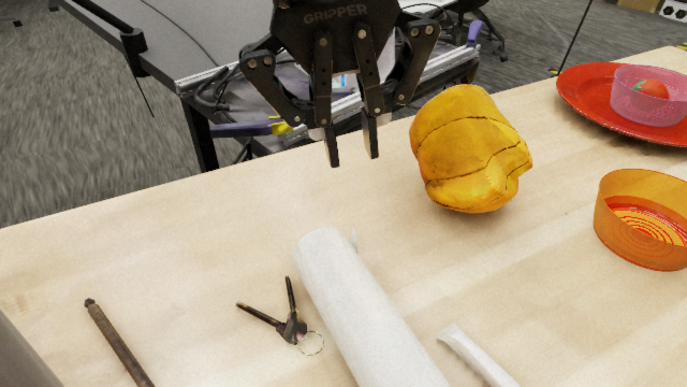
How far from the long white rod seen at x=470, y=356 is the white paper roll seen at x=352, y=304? 10.5 cm
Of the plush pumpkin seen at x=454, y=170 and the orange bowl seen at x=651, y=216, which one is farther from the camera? the orange bowl
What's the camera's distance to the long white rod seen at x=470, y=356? 33.6 cm
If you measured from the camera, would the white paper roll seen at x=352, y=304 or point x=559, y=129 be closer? the white paper roll seen at x=352, y=304
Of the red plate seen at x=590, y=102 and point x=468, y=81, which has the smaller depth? the red plate seen at x=590, y=102
